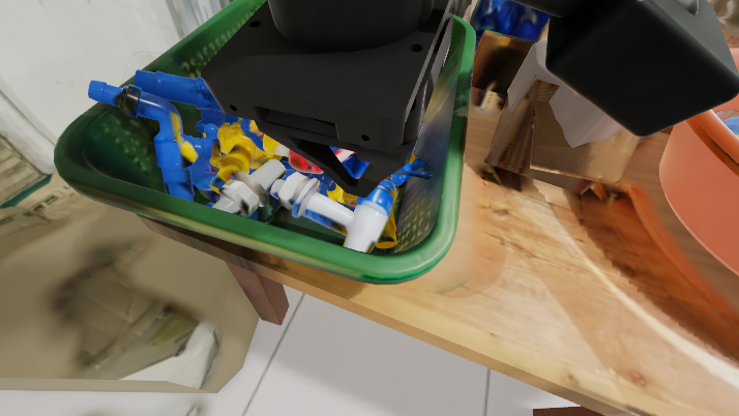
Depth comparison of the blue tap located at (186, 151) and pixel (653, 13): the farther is the blue tap located at (186, 151).
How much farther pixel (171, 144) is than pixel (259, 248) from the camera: 5.5 cm.
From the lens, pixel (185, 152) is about 24.1 cm away.
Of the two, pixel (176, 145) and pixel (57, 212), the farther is pixel (57, 212).
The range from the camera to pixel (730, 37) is 41.7 cm.
